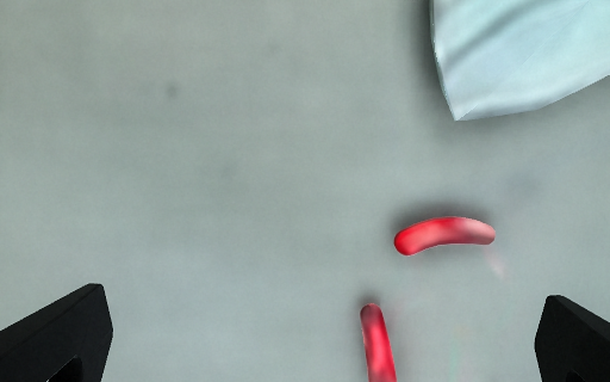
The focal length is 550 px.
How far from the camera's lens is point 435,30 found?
0.387 feet

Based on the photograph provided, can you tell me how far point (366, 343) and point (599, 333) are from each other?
8.4 cm

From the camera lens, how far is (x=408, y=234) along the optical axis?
149mm

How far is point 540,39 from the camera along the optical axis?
111 millimetres

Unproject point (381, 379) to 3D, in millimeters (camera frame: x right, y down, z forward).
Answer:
(23, 57, 169)

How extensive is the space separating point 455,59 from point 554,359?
63mm

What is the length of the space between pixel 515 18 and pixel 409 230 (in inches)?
2.39

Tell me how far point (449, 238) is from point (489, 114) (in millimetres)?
42

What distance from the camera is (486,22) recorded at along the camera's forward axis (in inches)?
4.50

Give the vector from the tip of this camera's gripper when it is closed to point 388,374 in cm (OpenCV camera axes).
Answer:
(2.2, 3.1, 5.4)

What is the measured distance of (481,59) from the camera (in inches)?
4.53

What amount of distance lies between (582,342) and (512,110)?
48mm

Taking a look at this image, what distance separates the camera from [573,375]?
0.100 metres

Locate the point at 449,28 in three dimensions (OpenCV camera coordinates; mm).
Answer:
(30, -34, 116)

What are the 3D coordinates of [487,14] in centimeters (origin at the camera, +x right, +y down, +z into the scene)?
(3.8, -3.6, 11.4)

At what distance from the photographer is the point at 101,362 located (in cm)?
11.3

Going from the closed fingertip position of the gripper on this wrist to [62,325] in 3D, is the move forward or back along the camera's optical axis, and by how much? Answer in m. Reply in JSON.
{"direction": "back", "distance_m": 0.020}

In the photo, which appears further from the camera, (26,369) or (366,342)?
(366,342)

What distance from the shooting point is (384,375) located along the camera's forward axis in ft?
0.553

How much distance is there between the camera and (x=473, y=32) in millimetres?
115

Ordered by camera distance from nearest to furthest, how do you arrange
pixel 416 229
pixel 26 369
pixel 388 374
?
pixel 26 369 → pixel 416 229 → pixel 388 374

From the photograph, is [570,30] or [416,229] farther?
[416,229]

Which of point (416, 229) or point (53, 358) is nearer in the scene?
point (53, 358)

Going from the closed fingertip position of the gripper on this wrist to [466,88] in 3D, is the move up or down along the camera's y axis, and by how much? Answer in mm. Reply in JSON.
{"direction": "up", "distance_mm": 47}

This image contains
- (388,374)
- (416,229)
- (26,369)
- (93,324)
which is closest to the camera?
(26,369)

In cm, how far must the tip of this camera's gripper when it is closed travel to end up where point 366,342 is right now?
5.6
